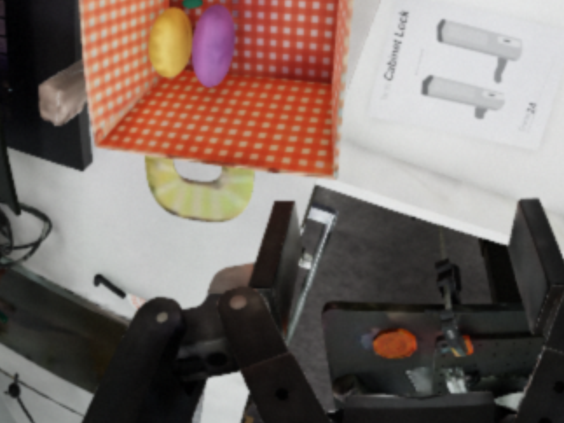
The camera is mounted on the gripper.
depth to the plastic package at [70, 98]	0.325 metres
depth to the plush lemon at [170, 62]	0.329 metres
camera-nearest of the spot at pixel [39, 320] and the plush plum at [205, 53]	The plush plum at [205, 53]
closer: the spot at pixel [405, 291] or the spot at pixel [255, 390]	The spot at pixel [255, 390]
